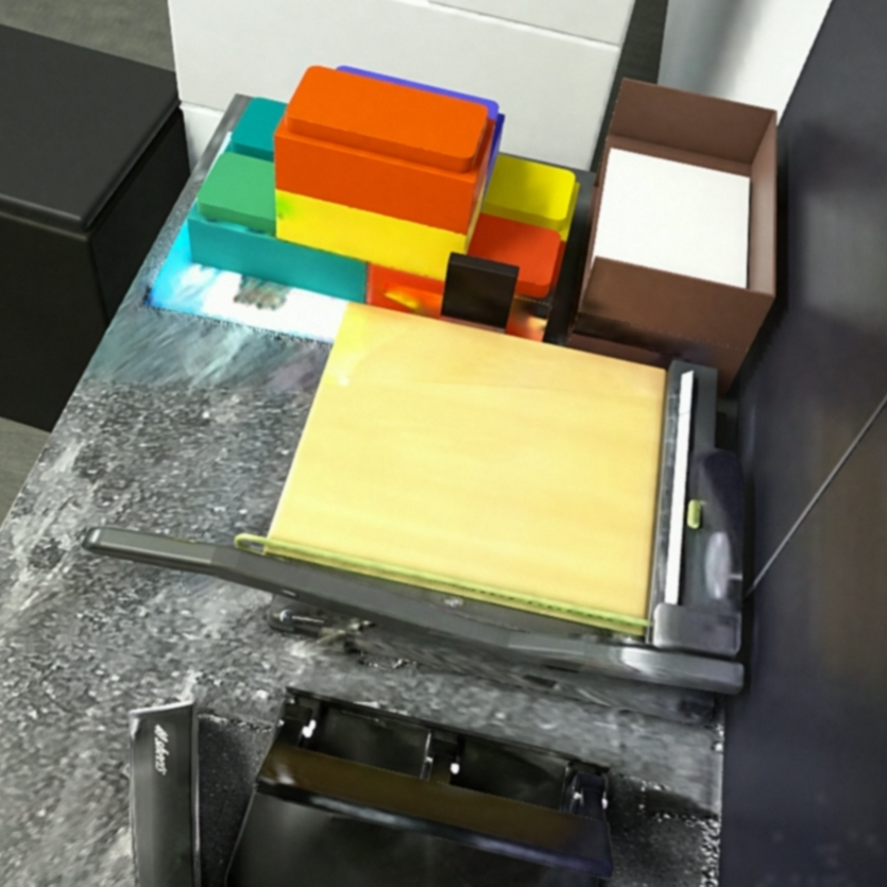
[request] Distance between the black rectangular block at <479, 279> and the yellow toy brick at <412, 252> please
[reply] roughly 8.0 centimetres
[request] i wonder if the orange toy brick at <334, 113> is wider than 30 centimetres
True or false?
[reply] false
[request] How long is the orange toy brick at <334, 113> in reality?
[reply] Around 18.9 centimetres long.
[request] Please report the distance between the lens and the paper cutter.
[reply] Approximately 88.2 centimetres.
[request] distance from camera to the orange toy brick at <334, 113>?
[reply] Maybe 95.1 centimetres.
